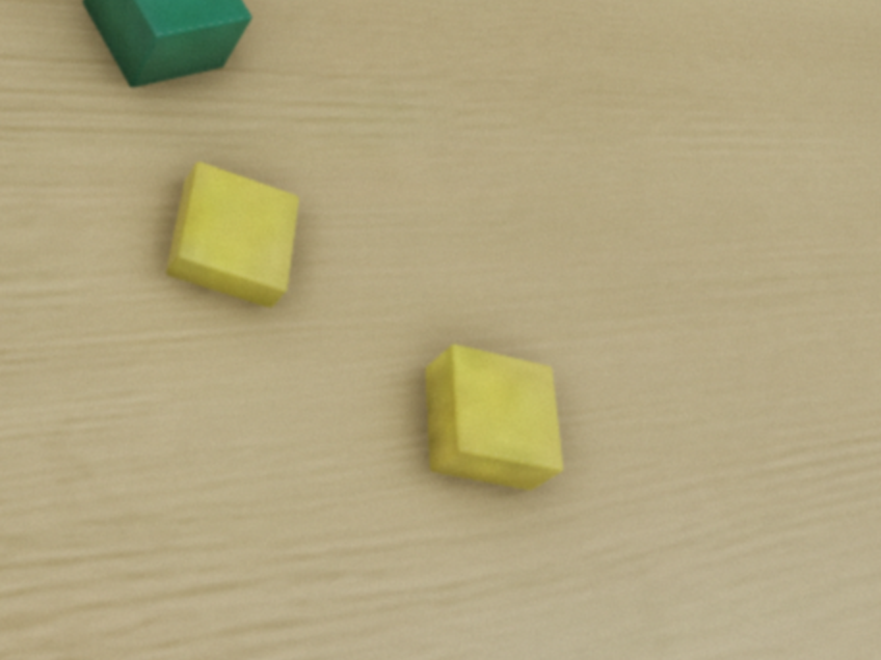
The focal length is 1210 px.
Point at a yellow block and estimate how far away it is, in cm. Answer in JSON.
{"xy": [509, 396], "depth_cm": 32.7}
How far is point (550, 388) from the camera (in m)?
0.33
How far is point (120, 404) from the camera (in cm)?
29.4
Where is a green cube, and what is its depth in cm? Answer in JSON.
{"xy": [176, 16], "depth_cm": 33.5}
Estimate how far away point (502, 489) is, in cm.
33.0
